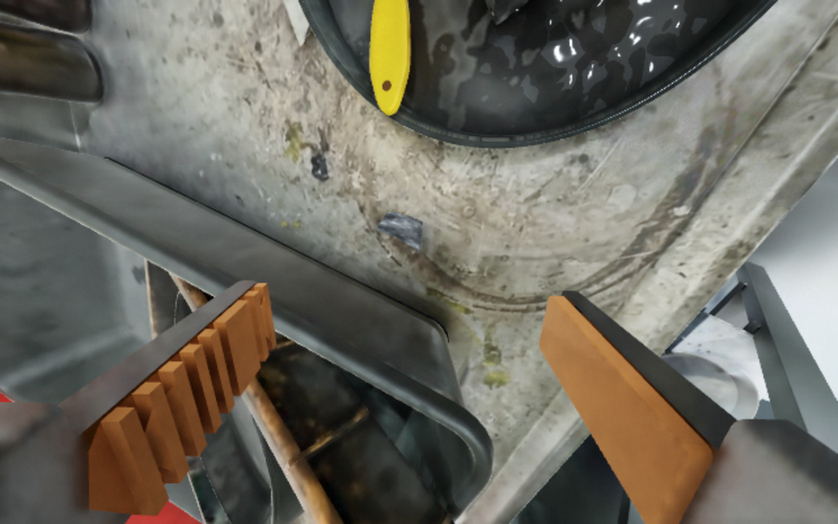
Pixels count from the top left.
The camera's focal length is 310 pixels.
Relative to the fingertips, the closer of the dark brown bottle at [34, 55] and the yellow paint brush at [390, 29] is the yellow paint brush.
The left/right displacement of the surface at [333, 391] relative to the tool tip is 5.9 centimeters to the left.
To reach the surface at [519, 336], the hand has to go right.
For pointing at the surface at [333, 391], the required shift in the wrist image is down.
Pointing the fingers straight at the surface at [423, 72] calls for a shift of 0.7 centimeters to the right and 8.3 centimeters up.
